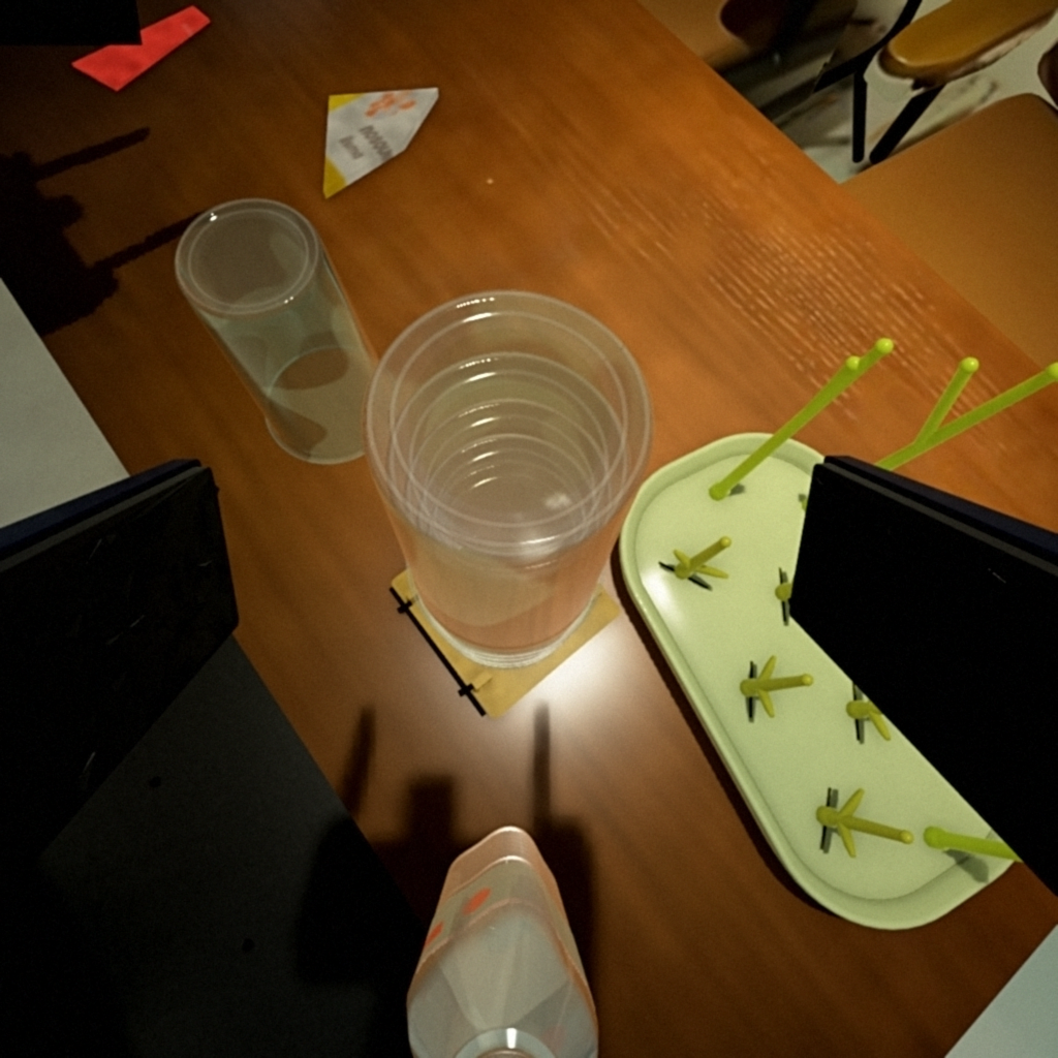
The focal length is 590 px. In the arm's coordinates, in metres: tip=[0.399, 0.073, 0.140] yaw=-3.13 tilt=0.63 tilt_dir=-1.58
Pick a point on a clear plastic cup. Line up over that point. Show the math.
Clear plastic cup: pixel (478, 463)
Going straight down, the gripper lands at: (507, 646)
Error right in the picture: about -0.008 m
Error up in the picture: about 0.031 m
Picture right, in the arm's axes = (cos(yaw), sin(yaw)) = (cos(-3.13), sin(-3.13)) = (-1.000, -0.012)
Picture up, in the arm's axes = (-sin(yaw), cos(yaw)) = (0.012, -1.000)
Move = error right * picture right + error up * picture up = -0.008 * (-1.000, -0.012) + 0.031 * (0.012, -1.000) = (0.008, -0.031) m
Goal = tip + move = (0.399, 0.073) + (0.008, -0.031) = (0.407, 0.042) m
Distance to move = sqrt(0.008^2 + (-0.031)^2) = 0.032 m
Lined up before moving (within 0.02 m)? 0.032 >= 0.02, so no
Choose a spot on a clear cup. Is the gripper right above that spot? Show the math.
Clear cup: pixel (316, 374)
Going straight down, the gripper lands at: (507, 646)
Error right in the picture: about -0.104 m
Error up in the picture: about 0.153 m
Picture right, in the arm's axes = (cos(yaw), sin(yaw)) = (cos(-3.13), sin(-3.13)) = (-1.000, -0.012)
Picture up, in the arm's axes = (-sin(yaw), cos(yaw)) = (0.012, -1.000)
Move = error right * picture right + error up * picture up = -0.104 * (-1.000, -0.012) + 0.153 * (0.012, -1.000) = (0.106, -0.152) m
Goal = tip + move = (0.399, 0.073) + (0.106, -0.152) = (0.505, -0.079) m
Distance to move = sqrt(0.106^2 + (-0.152)^2) = 0.185 m
Lined up (within 0.02 m)? 0.185 >= 0.02, so no
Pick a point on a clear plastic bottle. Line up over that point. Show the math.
Clear plastic bottle: pixel (494, 970)
Going straight down, the gripper lands at: (507, 646)
Error right in the picture: about -0.005 m
Error up in the picture: about -0.103 m
Picture right, in the arm's axes = (cos(yaw), sin(yaw)) = (cos(-3.13), sin(-3.13)) = (-1.000, -0.012)
Picture up, in the arm's axes = (-sin(yaw), cos(yaw)) = (0.012, -1.000)
Move = error right * picture right + error up * picture up = -0.005 * (-1.000, -0.012) + (-0.103) * (0.012, -1.000) = (0.004, 0.103) m
Goal = tip + move = (0.399, 0.073) + (0.004, 0.103) = (0.403, 0.176) m
Distance to move = sqrt(0.004^2 + 0.103^2) = 0.103 m
Lined up before moving (within 0.02 m)? 0.103 >= 0.02, so no
